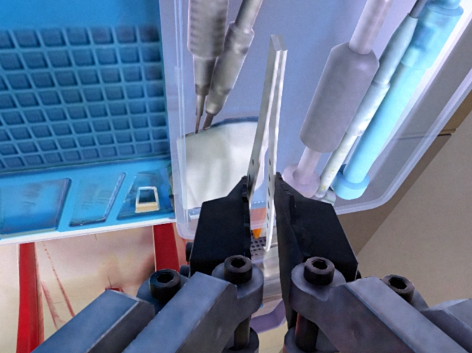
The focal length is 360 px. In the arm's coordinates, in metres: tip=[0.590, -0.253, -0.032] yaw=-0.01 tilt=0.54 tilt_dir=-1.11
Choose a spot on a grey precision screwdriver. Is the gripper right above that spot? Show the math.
Grey precision screwdriver: pixel (337, 104)
Going straight down, the gripper lands at: (240, 125)
Gap right in the picture ~ 0.034 m
Gap up in the picture ~ 0.014 m
Picture right, in the arm's axes = (cos(yaw), sin(yaw)) = (cos(-0.01), sin(-0.01)) = (1.000, -0.010)
Picture up, in the arm's axes = (-sin(yaw), cos(yaw)) = (0.010, 1.000)
Move = gap right * picture right + gap up * picture up = 0.034 * (1.000, -0.010) + 0.014 * (0.010, 1.000) = (0.034, 0.014) m
Goal = tip + move = (0.590, -0.253) + (0.034, 0.014) = (0.624, -0.239) m
Distance to move = sqrt(0.034**2 + 0.014**2) = 0.037 m
Lined up (within 0.02 m)? 0.037 >= 0.02, so no
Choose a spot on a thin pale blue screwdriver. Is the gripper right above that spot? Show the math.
Thin pale blue screwdriver: pixel (404, 39)
Going straight down, the gripper lands at: (240, 125)
Gap right in the picture ~ 0.055 m
Gap up in the picture ~ 0.035 m
Picture right, in the arm's axes = (cos(yaw), sin(yaw)) = (cos(-0.01), sin(-0.01)) = (1.000, -0.010)
Picture up, in the arm's axes = (-sin(yaw), cos(yaw)) = (0.010, 1.000)
Move = gap right * picture right + gap up * picture up = 0.055 * (1.000, -0.010) + 0.035 * (0.010, 1.000) = (0.055, 0.034) m
Goal = tip + move = (0.590, -0.253) + (0.055, 0.034) = (0.645, -0.219) m
Distance to move = sqrt(0.055**2 + 0.034**2) = 0.065 m
Lined up (within 0.02 m)? 0.065 >= 0.02, so no
